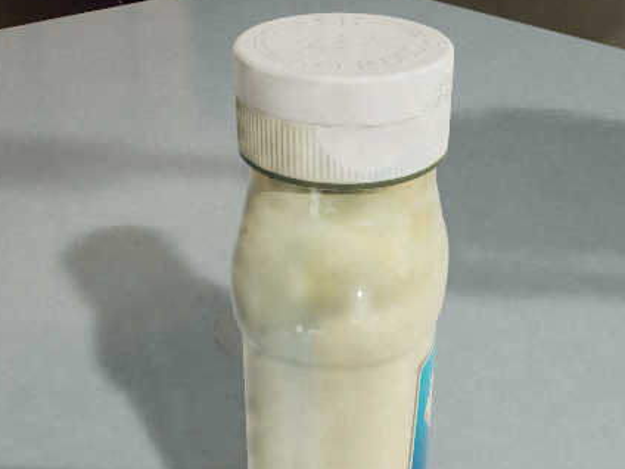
Which lies at the greater depth: the bottle at (x=373, y=310) or the point at (x=210, y=466)?
the point at (x=210, y=466)

Which would the camera see as farther away: the point at (x=148, y=75) or the point at (x=308, y=462)?
the point at (x=148, y=75)

The point at (x=55, y=227) vs the point at (x=31, y=413): how much deeper into the scene is the first?
approximately 10.4 centimeters

Measure the straight-line distance from the point at (x=308, y=462) to the bottle at (x=373, y=310).
approximately 3.9 centimeters

Depth reading at the point at (x=9, y=219)?
approximately 40.1 centimeters

what is distance between the point at (x=31, y=413) and the point at (x=9, y=219)
approximately 13.4 centimeters

I want to know how far the point at (x=618, y=213) is from the camera.
approximately 40.3 centimeters

